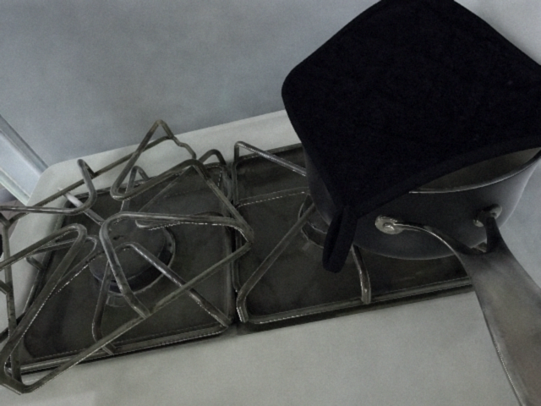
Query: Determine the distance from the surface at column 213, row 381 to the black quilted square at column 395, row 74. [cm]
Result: 27.3
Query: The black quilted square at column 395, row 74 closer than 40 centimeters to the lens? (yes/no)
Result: yes
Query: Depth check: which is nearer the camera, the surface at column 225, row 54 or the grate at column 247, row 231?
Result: grate at column 247, row 231
